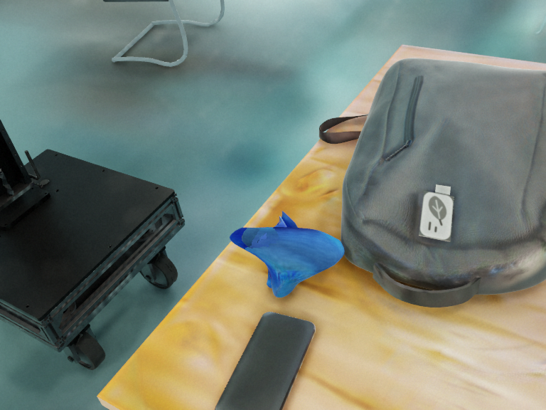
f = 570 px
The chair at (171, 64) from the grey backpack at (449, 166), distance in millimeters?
2539 mm

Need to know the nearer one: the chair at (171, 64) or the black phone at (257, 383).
The black phone

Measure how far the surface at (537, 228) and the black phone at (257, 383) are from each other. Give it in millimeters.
396 mm

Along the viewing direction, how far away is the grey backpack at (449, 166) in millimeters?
782 mm

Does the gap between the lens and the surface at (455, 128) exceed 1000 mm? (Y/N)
N

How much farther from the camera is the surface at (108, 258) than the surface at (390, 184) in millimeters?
706 mm

